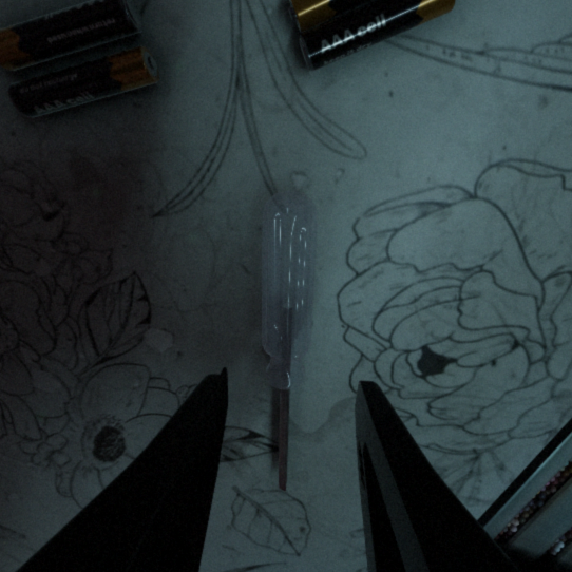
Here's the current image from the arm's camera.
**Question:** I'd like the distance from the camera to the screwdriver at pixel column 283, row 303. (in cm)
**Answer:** About 11.4 centimetres

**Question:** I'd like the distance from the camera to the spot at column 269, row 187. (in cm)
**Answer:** About 11.3 centimetres

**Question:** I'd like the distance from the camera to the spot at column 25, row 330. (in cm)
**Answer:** About 14.9 centimetres

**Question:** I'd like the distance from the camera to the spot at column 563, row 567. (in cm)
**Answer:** About 20.4 centimetres

